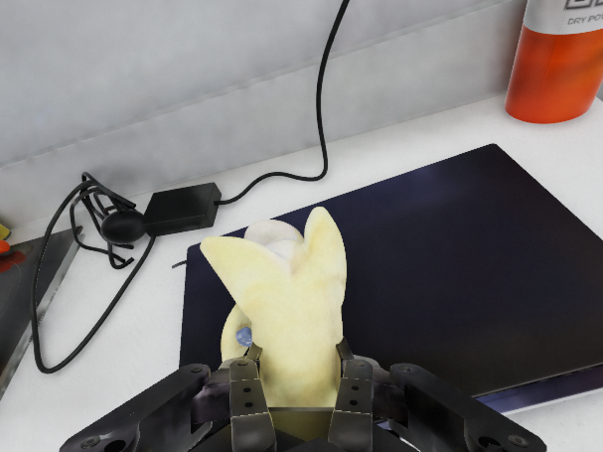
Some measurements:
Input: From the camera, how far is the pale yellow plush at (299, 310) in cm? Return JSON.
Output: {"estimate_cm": 15.5}
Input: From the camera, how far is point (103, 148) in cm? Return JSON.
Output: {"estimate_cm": 45.5}
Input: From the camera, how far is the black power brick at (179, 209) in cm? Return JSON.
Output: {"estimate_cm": 40.9}
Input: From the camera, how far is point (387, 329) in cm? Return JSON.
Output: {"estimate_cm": 23.3}
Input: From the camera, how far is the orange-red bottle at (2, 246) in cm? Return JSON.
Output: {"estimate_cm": 48.0}
